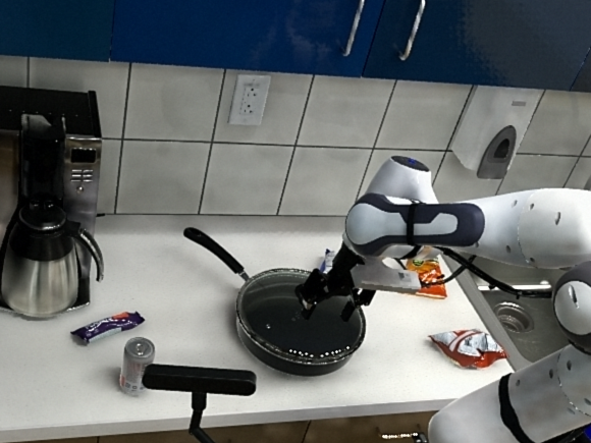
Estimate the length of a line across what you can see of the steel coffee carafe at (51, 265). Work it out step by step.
Actual span ≈ 18.9 cm
Endpoints: (4, 263), (103, 269)
Span in the image = √((103 - 4)² + (269 - 263)²) = 99 px
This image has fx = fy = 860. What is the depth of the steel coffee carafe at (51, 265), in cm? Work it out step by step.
Depth = focal length × actual span / span in the image = 860 × 18.9 / 99 = 164.2 cm
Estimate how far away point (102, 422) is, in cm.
156.2
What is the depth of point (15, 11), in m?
1.252
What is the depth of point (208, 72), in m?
1.810
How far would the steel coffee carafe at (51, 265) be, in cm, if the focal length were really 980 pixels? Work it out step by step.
Depth = focal length × actual span / span in the image = 980 × 18.9 / 99 = 187.1 cm
